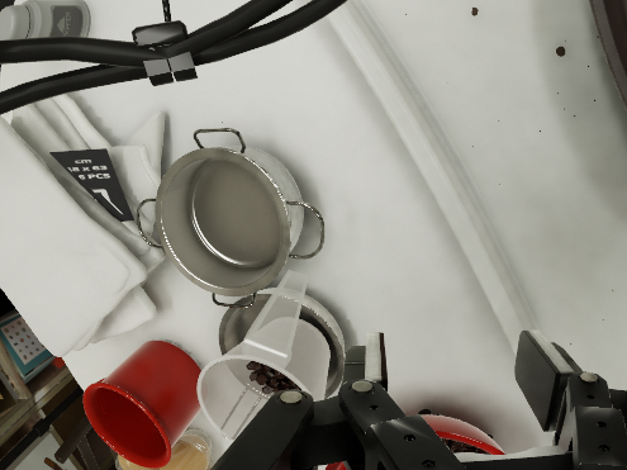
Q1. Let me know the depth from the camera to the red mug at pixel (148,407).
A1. roughly 30.9 cm

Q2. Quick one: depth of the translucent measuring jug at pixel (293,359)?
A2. roughly 26.8 cm

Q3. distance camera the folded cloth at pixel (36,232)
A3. roughly 28.9 cm

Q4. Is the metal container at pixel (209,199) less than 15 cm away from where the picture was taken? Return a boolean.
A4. false

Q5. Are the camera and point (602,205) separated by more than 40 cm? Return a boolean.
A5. false

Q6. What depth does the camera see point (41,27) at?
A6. roughly 26.0 cm

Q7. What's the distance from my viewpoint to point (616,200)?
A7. roughly 22.9 cm

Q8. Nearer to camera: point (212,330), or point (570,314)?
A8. point (570,314)

